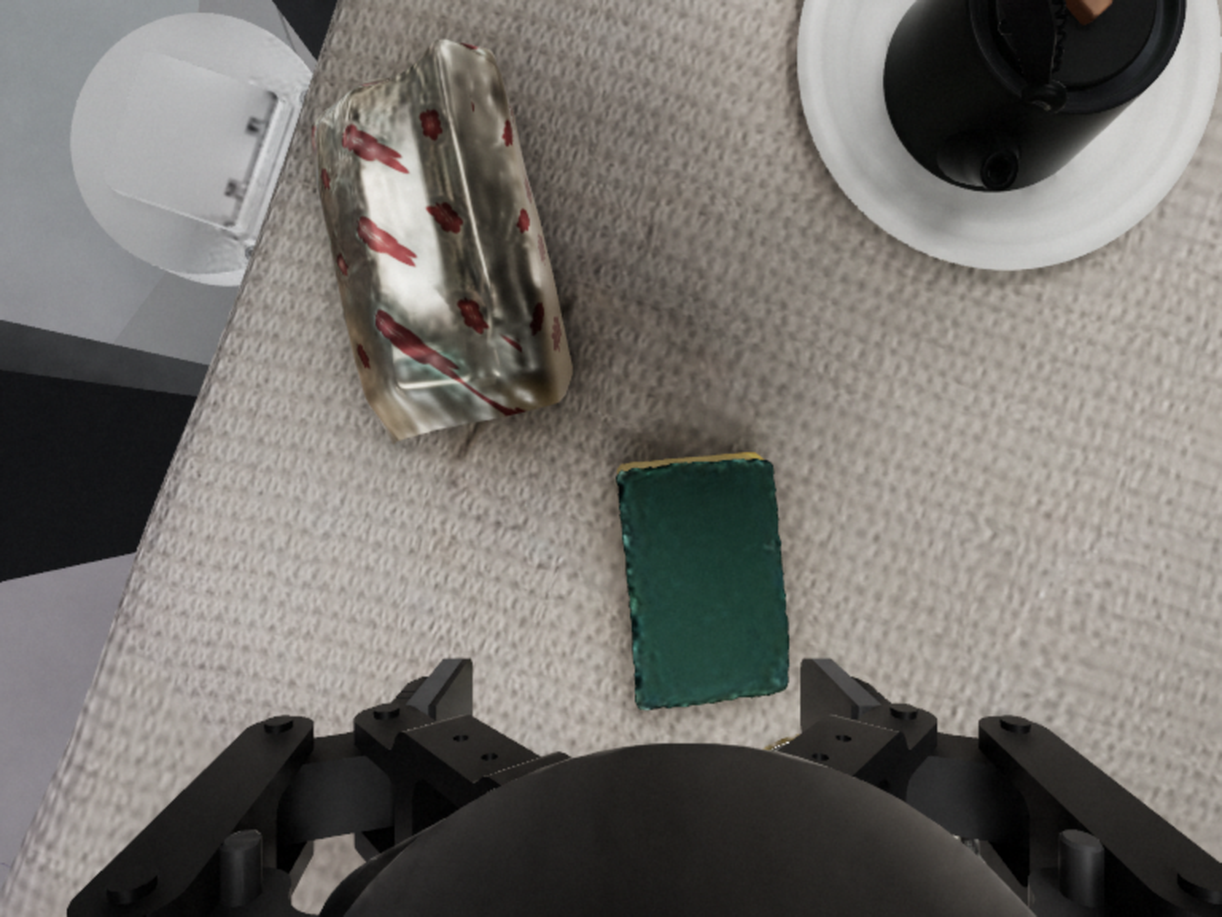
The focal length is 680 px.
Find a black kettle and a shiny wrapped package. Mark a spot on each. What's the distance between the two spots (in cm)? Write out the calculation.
Black kettle: pixel (934, 80), depth ≈ 26.3 cm
Shiny wrapped package: pixel (428, 171), depth ≈ 25.8 cm
Offset across the image ≈ 19.8 cm
Depth offset = 26.3 - 25.8 = 0.5 cm
Straight-line distance = √(offset across the image² + depth offset²) = √(19.8² + 0.5²) = 19.8 cm
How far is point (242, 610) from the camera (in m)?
0.294
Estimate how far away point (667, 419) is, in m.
0.299
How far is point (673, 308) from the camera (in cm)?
29.9
